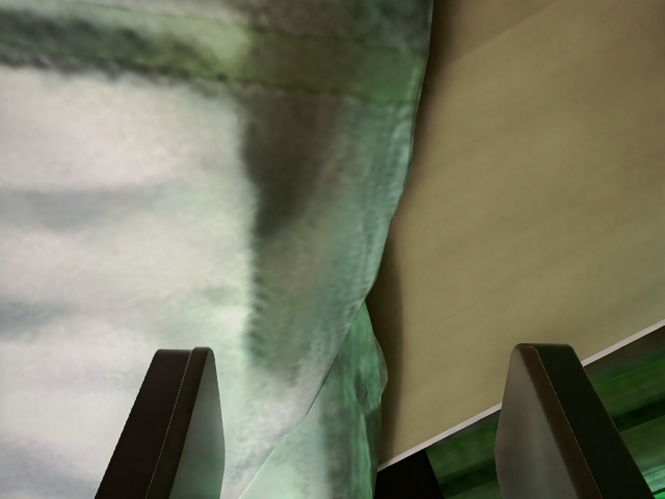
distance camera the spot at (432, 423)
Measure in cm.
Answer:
11.7 cm
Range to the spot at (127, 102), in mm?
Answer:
70 mm
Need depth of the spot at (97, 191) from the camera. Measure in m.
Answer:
0.075 m
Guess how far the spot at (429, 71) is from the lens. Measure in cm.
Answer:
8.3 cm
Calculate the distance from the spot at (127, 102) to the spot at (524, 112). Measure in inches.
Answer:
2.2 in
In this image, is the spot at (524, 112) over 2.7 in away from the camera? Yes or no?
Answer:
yes
